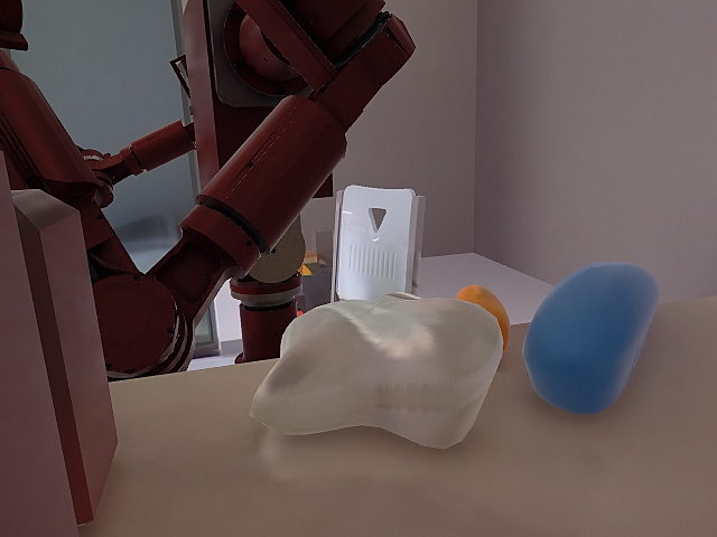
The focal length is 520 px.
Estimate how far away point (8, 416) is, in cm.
9.4
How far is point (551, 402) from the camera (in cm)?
20.6
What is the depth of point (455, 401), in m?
0.168
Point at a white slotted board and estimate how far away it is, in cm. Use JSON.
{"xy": [356, 275], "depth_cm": 180.2}
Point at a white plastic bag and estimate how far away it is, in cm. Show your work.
Pixel: (335, 352)
Edge pixels: (280, 357), (492, 377)
Size in the image = √((492 - 280)² + (377 - 357)²) = 213 px
Physical size ≈ 7.9 cm
Depth = focal length × physical size / size in the image = 520 × 7.9 / 213 = 19.3 cm
